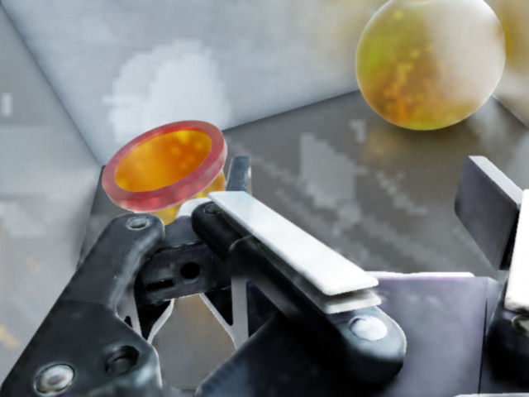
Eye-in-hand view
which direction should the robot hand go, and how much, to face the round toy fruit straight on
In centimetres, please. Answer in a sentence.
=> Aiming the tool tip at the round toy fruit without moving forward requires 3.5 cm right and 2.1 cm up.
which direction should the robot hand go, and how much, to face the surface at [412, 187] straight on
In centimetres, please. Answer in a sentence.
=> Aiming the tool tip at the surface at [412, 187] without moving forward requires 3.7 cm right and 2.7 cm down.
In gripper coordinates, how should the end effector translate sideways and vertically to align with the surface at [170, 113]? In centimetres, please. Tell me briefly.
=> It's 9.2 cm left and 1.8 cm down.
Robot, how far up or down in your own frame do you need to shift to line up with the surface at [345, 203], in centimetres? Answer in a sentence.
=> To line the gripper up with the surface at [345, 203] in its own frame, it must move 3.5 cm down.
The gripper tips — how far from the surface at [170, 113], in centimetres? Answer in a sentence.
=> Measured from the fingertips, the surface at [170, 113] is 15.8 cm away.
